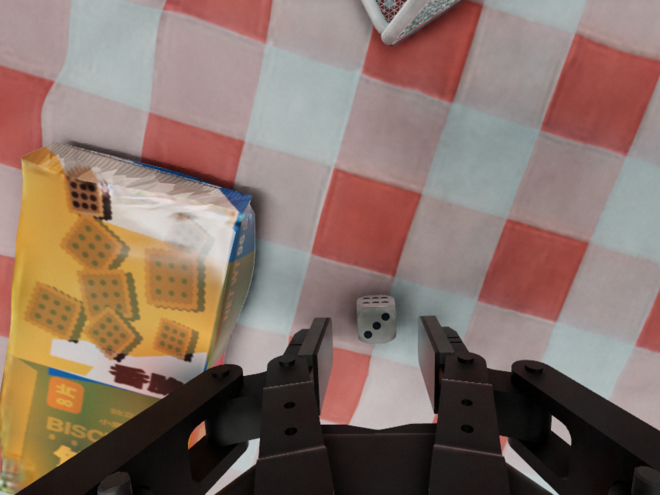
the wire mesh holder at (x=390, y=34) in-plane TCP correction: Right by 6 millimetres; up by 123 millimetres.
the wire mesh holder at (x=390, y=34) observed depth: 141 millimetres.
the small white die at (x=377, y=319) distance along gripper axis: 6 millimetres.
the surface at (x=655, y=21) distance along gripper axis: 24 millimetres.
finger-to-surface at (x=535, y=346) gap: 83 millimetres.
